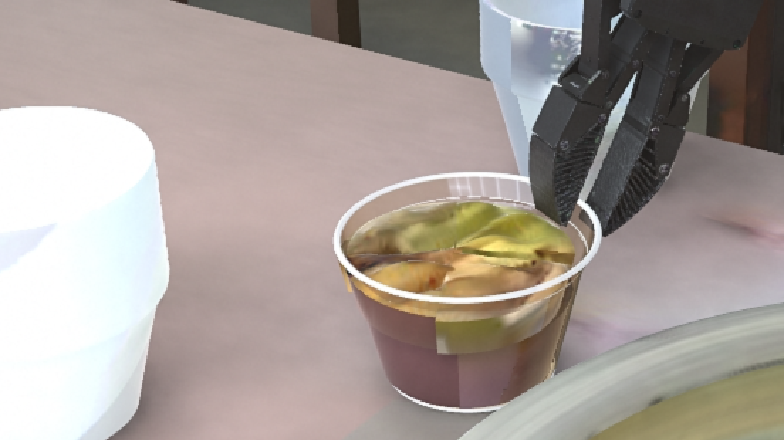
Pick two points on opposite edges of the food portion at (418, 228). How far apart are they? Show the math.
True size: about 5.9 cm
Endpoints: (353, 235), (457, 224)
Size in pixels = sqrt((457 - 353)^2 + (235 - 224)^2) = 105 px
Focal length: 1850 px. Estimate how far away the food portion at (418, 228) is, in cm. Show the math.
Depth = focal length * true size / size in pixels = 1850 * 5.9 / 105 = 104.0 cm
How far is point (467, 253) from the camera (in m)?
1.012
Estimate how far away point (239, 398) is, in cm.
104.5
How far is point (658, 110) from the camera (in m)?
1.011
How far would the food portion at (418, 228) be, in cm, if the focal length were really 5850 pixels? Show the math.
Depth = focal length * true size / size in pixels = 5850 * 5.9 / 105 = 328.7 cm
